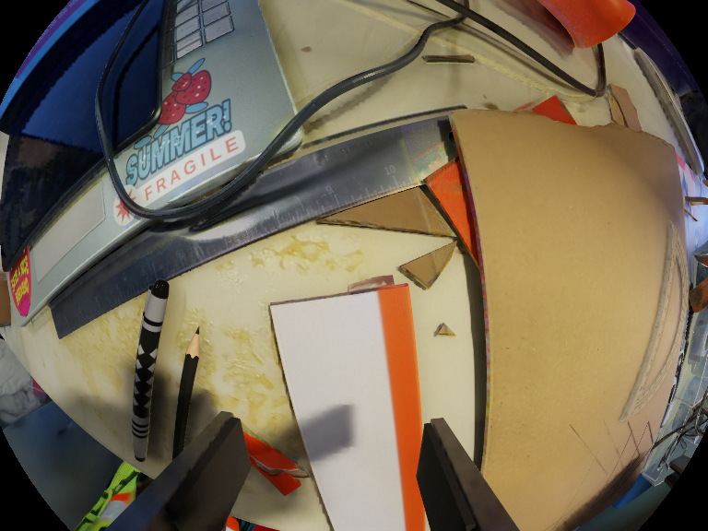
> Camera-to-black cable seen at (x=265, y=158) range?
3.5 inches
> For this image, determine the depth of point (x=281, y=76).
3.7 inches
> How far back from the lens is the metal ruler seen at (x=160, y=247)?
4.2 inches
> What is the depth value of the brown cardboard sheet seen at (x=548, y=320)?
4.1 inches
> How far off is the orange card offcut seen at (x=450, y=191) from whoever took this picture?
4.1 inches
> what's the real distance the brown cardboard sheet seen at (x=548, y=320) to the orange card offcut seen at (x=450, y=191)
3.1 inches
> How far does point (x=88, y=320) lie from the point of view of this shot?
4.3 inches
